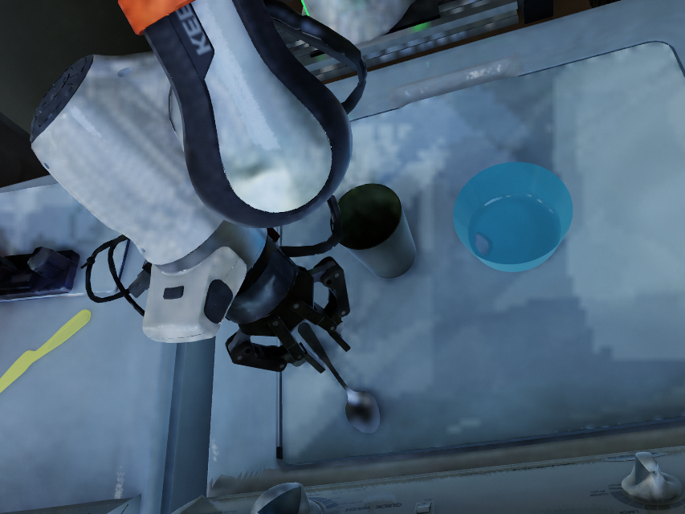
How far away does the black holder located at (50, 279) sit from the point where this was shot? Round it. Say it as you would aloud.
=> seventy-nine centimetres
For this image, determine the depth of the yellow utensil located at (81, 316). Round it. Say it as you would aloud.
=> seventy-seven centimetres
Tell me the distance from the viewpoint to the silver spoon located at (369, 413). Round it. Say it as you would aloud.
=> fifty-seven centimetres
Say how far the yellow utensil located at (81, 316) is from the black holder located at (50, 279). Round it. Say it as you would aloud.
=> eight centimetres
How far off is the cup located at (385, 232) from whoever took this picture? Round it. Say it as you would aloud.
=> sixty-five centimetres
